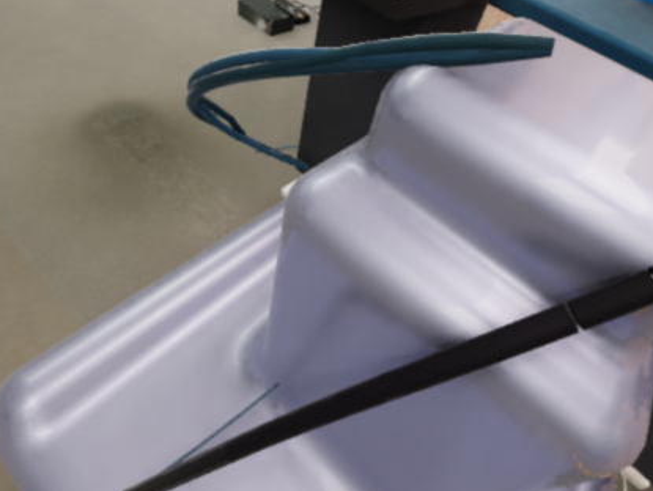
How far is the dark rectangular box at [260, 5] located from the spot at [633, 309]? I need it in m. about 1.936 metres
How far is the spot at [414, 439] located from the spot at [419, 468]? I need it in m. about 0.038 metres
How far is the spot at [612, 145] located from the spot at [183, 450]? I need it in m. about 0.454 metres
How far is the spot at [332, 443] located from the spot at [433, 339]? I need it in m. about 0.256 metres
